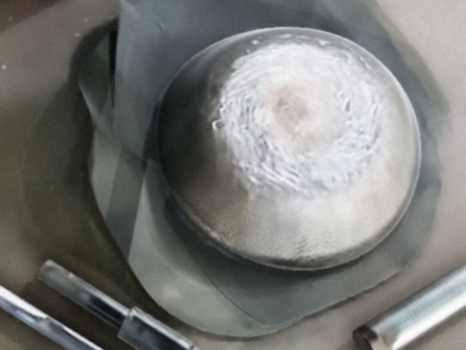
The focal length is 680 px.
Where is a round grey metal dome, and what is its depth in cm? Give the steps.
Location: (312, 102)
Opposite edges: (156, 148), (420, 148)
Apparent size = 420 − 156 = 264 px
True size ≈ 19.3 cm
Depth = focal length × true size ÷ apparent size = 680 × 19.3 ÷ 264 = 49.7 cm
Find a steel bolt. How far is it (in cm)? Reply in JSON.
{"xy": [58, 332], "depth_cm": 43.8}
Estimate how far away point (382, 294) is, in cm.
47.9
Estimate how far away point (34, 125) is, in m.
0.525
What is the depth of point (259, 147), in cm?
46.2
